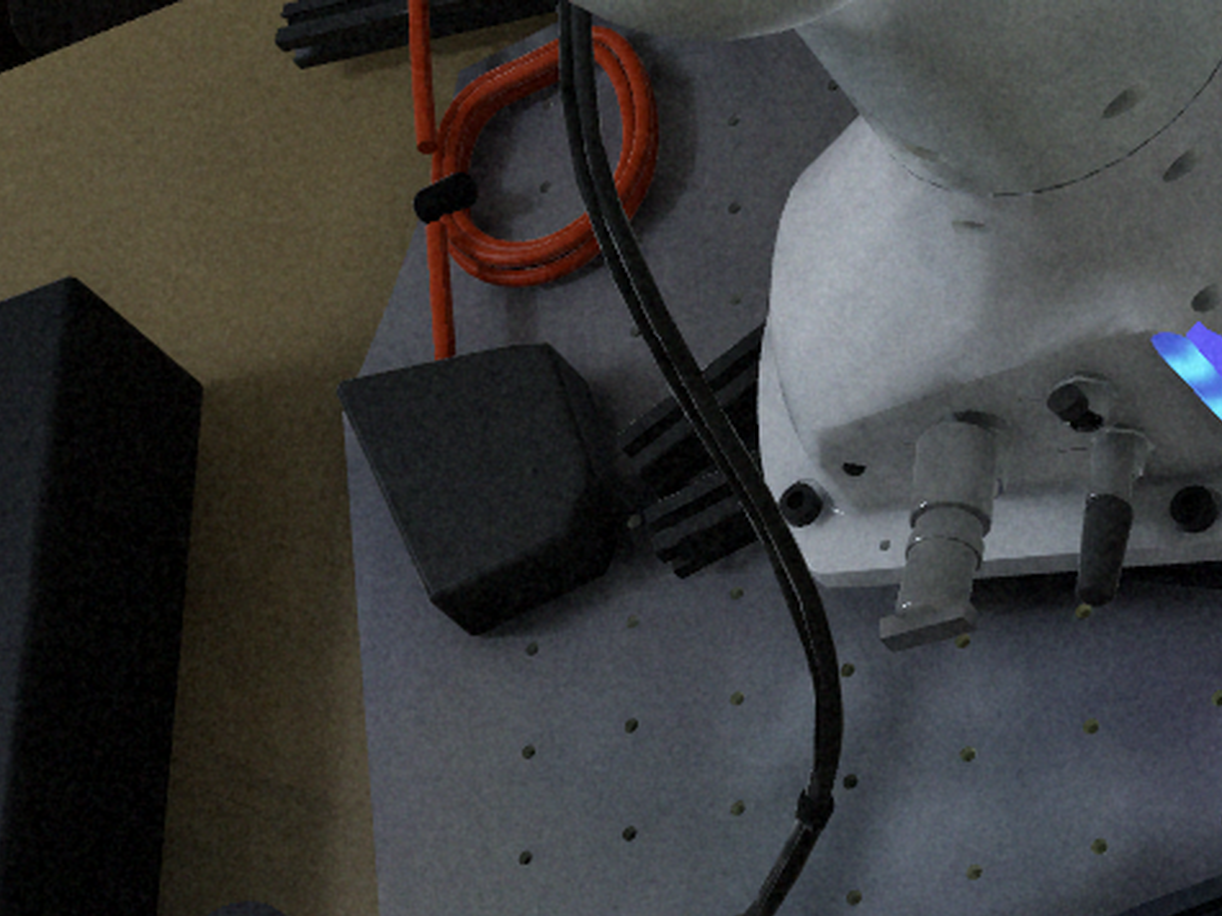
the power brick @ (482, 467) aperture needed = 8 centimeters
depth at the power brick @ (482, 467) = 105 centimeters
